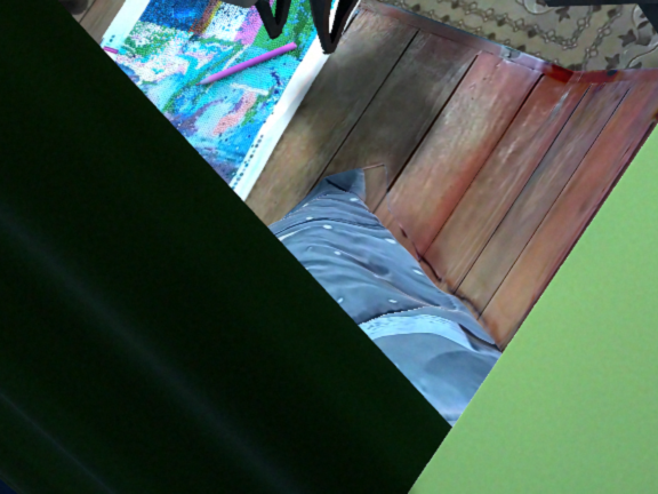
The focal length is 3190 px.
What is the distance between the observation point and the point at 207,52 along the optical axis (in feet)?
10.978

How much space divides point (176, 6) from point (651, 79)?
0.658 metres

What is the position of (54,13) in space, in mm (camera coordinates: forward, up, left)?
(1738, 127, 150)

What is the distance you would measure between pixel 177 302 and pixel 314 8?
0.999 metres

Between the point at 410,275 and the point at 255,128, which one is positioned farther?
the point at 255,128

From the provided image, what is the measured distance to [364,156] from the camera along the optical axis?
3175mm

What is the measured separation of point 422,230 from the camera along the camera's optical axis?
3092mm

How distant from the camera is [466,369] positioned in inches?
108.64

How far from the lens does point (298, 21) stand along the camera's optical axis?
3.309 m

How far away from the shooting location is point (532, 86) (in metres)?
3.120

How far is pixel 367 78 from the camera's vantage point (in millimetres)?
3227

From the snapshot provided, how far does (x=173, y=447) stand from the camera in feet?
7.168

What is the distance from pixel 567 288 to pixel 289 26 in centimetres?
130.7

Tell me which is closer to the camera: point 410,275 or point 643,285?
point 643,285

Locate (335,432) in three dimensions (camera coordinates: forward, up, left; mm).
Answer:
(2096, -122, -4)

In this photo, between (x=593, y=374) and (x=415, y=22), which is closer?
(x=593, y=374)

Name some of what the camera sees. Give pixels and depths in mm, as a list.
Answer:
- purple pen (229,70): 3308 mm

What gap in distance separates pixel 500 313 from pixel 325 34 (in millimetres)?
307
